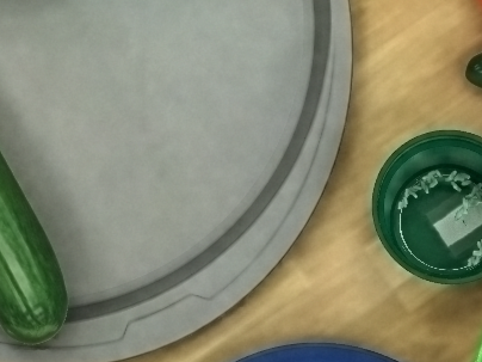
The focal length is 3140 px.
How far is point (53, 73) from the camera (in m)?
1.633
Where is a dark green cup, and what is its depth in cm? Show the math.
Pixel: (442, 231)
Endpoints: (449, 130), (449, 284)
Size in the image = 284 - 130 = 154 px
Actual size ≈ 7.5 cm
Distance = focal length · actual size / size in the image = 3140 · 7.5 / 154 = 152.9 cm
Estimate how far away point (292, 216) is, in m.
1.604
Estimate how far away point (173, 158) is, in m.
1.622
